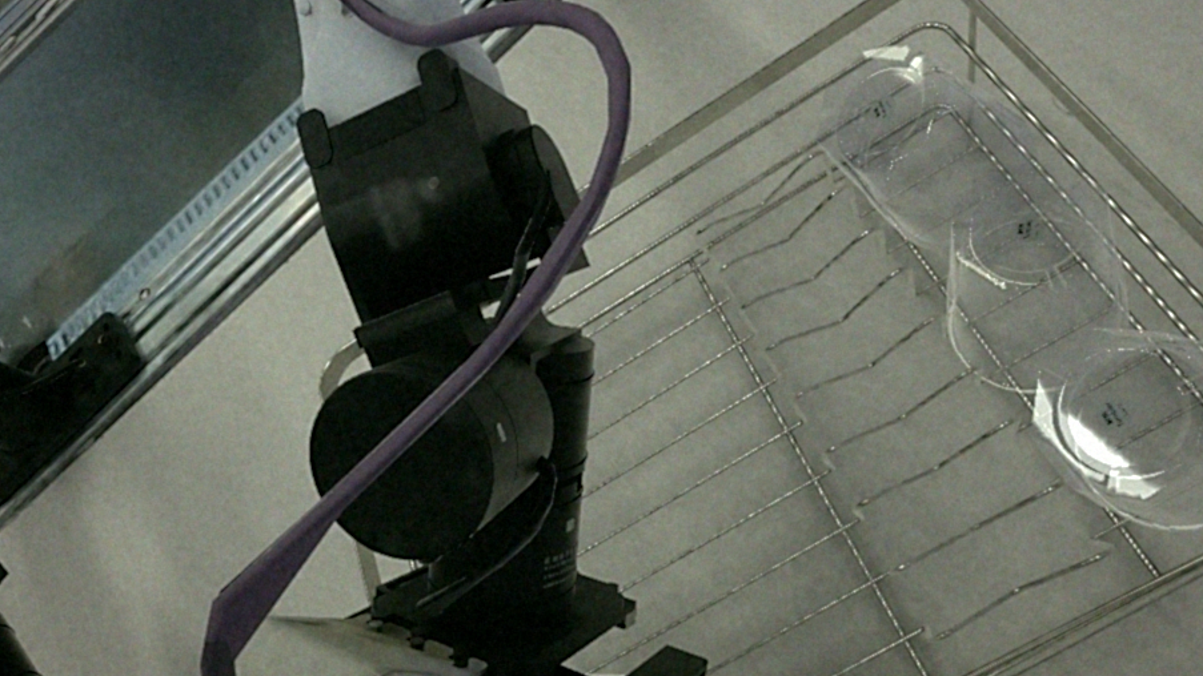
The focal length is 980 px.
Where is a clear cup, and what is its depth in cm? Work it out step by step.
Location: (921, 174)
Edge pixels: (864, 192), (972, 82)
Apparent size = sqrt((972 - 864)^2 + (192 - 82)^2) = 154 px
True size: about 7.3 cm
Depth = focal length * true size / apparent size = 980 * 7.3 / 154 = 46.5 cm
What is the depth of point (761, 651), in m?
0.506
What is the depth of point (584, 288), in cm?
57.6
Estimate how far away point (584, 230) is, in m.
0.206
